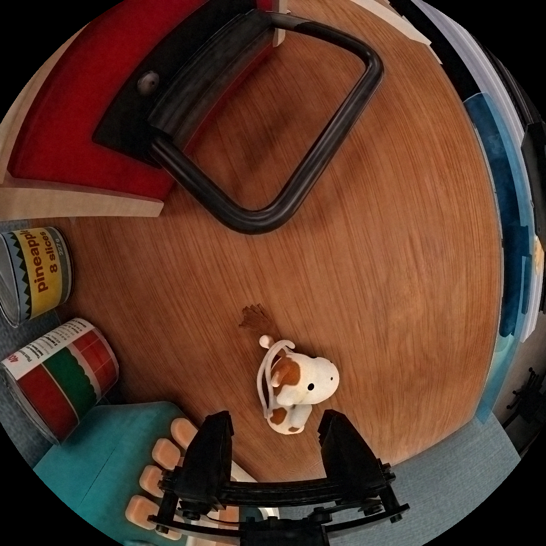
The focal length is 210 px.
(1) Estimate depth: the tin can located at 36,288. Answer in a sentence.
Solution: Looking through the camera, the tin can located at 36,288 is about 2.8 in away.
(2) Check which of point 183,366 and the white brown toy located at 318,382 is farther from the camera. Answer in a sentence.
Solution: Seen from the camera, of point 183,366 and the white brown toy located at 318,382 the further one is point 183,366.
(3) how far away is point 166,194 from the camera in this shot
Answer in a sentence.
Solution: The distance from the camera to point 166,194 comes out to 3.8 in.
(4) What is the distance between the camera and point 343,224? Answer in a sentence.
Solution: From the viewpoint of this photo, point 343,224 is 4.0 in away.
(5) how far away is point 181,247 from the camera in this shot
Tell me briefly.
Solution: The distance from the camera to point 181,247 is 4.1 in.
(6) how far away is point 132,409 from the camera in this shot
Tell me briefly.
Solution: Looking through the camera, point 132,409 is about 4.1 in away.
